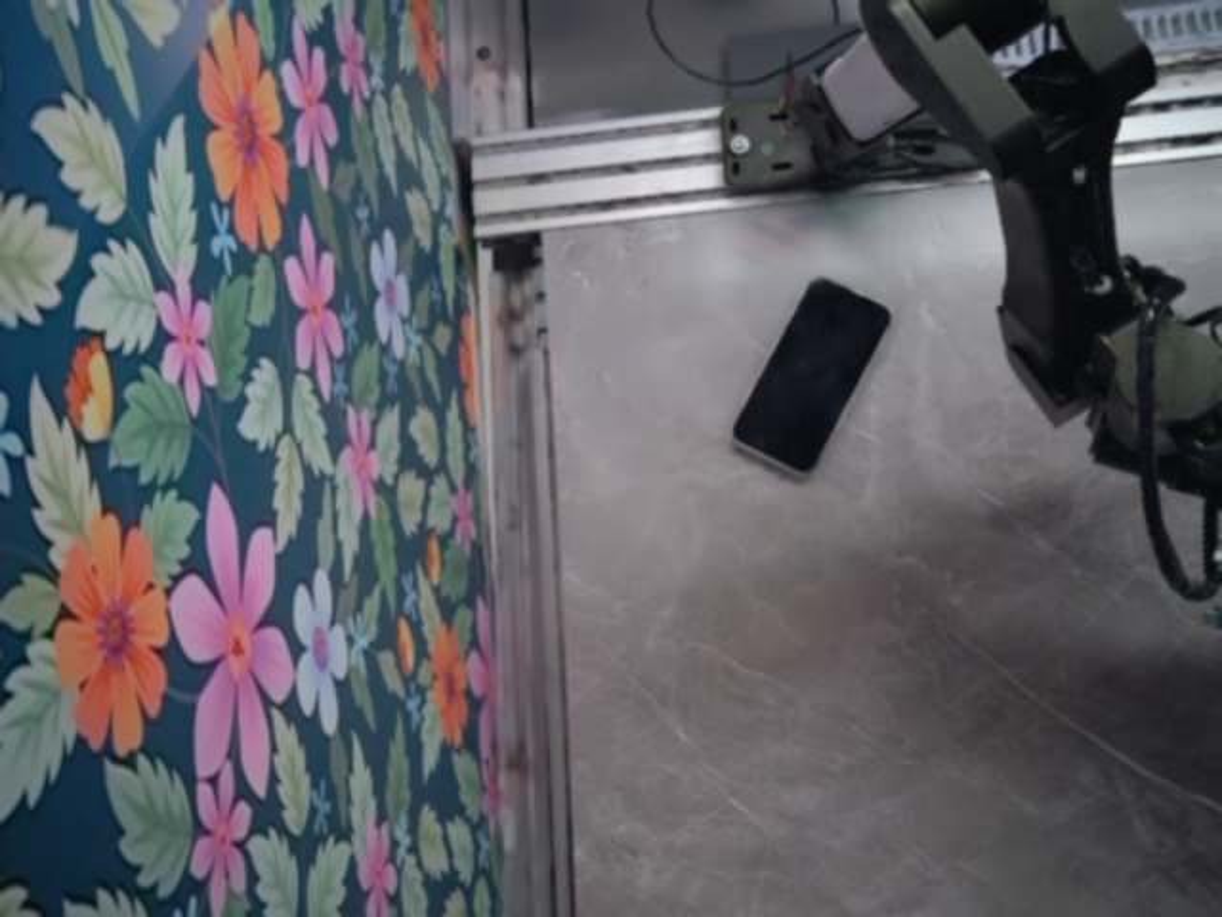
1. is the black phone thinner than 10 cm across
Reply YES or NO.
YES
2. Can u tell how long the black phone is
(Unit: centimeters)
approx. 14.9 cm
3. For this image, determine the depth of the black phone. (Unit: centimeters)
approx. 108.9 cm
